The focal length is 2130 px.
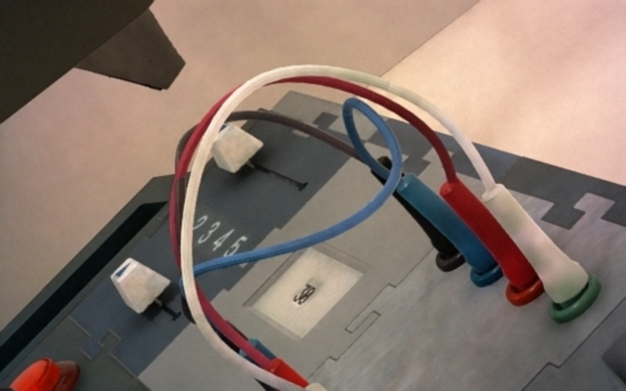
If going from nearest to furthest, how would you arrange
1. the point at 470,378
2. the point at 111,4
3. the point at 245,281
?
the point at 111,4, the point at 470,378, the point at 245,281

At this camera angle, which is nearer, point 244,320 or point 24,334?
point 244,320

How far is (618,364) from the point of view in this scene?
0.453 metres

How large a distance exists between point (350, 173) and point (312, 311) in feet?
0.224

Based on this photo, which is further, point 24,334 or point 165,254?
point 24,334

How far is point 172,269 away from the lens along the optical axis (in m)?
0.693

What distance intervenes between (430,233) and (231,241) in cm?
14.7

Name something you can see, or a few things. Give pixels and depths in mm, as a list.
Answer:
- white plug [558, 285]: 471 mm
- red patch cable [406, 115]: 484 mm
- blue patch cable [348, 119]: 499 mm

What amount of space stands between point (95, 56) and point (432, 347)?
0.234 m

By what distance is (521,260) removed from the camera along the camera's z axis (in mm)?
492

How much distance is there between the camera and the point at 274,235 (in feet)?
2.130

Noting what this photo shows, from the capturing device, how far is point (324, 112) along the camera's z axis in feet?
2.307

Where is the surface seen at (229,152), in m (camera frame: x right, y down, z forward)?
(-0.028, -0.014, 0.707)

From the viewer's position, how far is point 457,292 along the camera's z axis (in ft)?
1.724

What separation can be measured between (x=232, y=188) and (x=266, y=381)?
268 mm

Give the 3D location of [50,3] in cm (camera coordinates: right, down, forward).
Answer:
(-4.3, -3.2, 35.0)

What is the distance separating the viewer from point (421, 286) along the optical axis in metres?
0.544

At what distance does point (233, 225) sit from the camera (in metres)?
0.683
